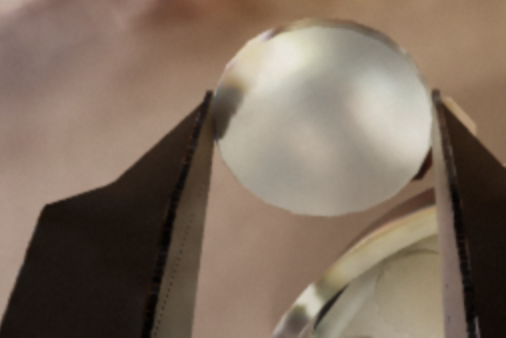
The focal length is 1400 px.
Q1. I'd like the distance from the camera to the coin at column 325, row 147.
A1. About 16 cm from the camera.

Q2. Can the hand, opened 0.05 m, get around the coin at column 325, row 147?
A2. Yes

